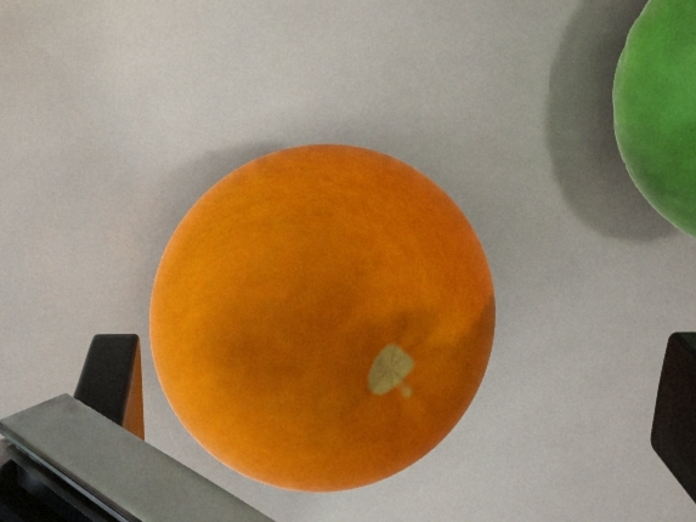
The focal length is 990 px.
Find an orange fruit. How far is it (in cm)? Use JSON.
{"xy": [284, 318], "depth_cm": 17.5}
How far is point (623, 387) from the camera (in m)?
0.29
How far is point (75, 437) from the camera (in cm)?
10.5
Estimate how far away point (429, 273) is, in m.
0.18
